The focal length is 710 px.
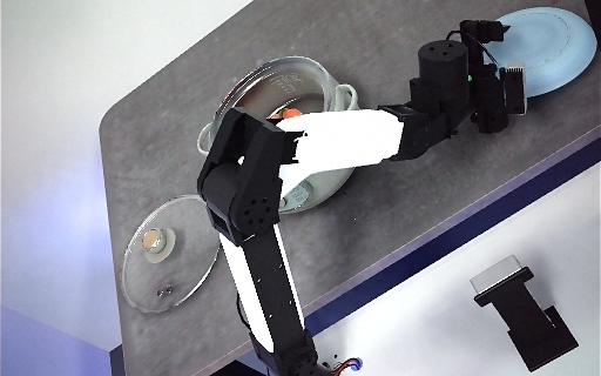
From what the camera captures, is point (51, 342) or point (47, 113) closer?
point (47, 113)

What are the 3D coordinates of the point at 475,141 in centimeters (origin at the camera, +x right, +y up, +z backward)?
(26.6, 7.0, -107.3)

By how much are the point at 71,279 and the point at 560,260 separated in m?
1.54

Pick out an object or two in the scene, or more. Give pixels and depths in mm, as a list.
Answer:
- clear glass lid [180, 252]: 1257 mm

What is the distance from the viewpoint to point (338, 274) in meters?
1.09

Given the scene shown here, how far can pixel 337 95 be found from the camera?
3.639 feet

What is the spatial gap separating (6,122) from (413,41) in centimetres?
96.0

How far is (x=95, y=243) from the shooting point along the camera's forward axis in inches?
78.37

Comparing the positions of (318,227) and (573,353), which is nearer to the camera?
(573,353)

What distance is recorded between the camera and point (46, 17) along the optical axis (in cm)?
147.1

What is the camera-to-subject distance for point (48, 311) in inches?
84.39

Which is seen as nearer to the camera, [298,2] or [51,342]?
[298,2]

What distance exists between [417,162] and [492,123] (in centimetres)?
14.4

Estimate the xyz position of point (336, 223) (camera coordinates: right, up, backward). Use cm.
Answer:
(5.8, -5.8, -113.9)

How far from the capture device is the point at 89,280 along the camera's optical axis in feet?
6.87

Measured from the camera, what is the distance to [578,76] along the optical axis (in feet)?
3.39

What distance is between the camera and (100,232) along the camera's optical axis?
6.439 feet

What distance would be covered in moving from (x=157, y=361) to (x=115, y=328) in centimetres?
116.3
